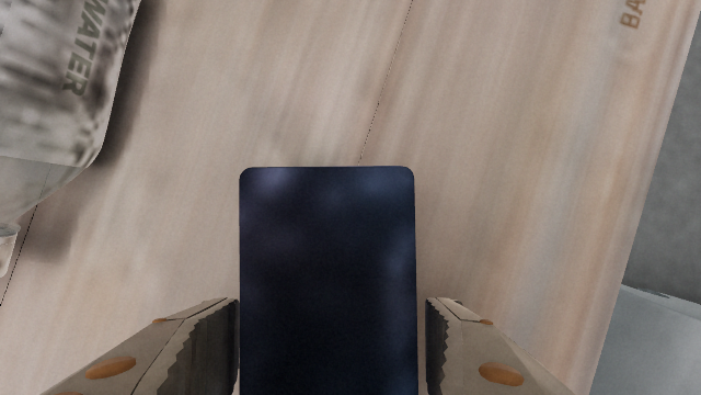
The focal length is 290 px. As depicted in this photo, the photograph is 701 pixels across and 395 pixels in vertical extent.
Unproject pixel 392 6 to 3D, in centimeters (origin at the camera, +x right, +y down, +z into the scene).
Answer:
(2.2, -10.1, 15.2)

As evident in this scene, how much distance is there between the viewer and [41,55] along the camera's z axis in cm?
10.7

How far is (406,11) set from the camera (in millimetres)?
151

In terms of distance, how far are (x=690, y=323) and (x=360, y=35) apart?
1.626 feet

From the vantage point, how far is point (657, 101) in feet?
0.49

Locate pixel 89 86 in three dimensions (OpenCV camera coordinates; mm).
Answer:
(-115, -49, 126)

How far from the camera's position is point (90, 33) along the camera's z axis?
122 mm

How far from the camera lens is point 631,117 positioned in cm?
14.9

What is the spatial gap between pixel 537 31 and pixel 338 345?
0.588 feet

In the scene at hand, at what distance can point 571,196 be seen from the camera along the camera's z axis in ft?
0.48

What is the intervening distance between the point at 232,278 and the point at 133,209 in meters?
0.06

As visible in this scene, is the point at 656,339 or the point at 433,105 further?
the point at 656,339

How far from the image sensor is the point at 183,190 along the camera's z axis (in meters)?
0.15

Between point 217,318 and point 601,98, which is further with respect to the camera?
point 601,98

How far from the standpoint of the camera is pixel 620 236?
0.15 m

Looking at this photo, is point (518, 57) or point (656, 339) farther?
point (656, 339)

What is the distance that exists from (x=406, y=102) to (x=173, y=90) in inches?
4.81
